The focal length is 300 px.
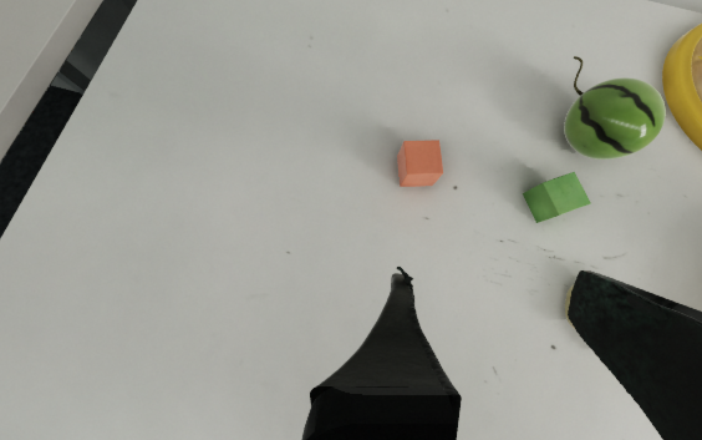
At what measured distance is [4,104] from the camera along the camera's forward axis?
12.83 inches

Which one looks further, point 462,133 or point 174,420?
point 462,133

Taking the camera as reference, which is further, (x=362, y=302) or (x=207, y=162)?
(x=207, y=162)

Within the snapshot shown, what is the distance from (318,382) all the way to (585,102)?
36.0 cm

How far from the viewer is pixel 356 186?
30.8 centimetres

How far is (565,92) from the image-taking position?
1.111ft

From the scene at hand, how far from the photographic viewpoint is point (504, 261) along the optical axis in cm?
29.3

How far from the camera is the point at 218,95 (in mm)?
329

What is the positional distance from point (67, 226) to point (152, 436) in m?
0.21

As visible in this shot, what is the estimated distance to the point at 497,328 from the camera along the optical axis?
27.9 centimetres

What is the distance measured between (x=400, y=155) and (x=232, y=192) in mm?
175

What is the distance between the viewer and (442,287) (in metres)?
0.29

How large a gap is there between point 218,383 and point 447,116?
1.141 feet

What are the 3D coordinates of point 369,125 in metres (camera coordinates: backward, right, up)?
(-0.324, 0.020, 0.104)

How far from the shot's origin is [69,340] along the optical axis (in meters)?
0.27

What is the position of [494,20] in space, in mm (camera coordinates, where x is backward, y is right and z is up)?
(-360, 178, 246)

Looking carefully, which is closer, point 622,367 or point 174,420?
point 622,367
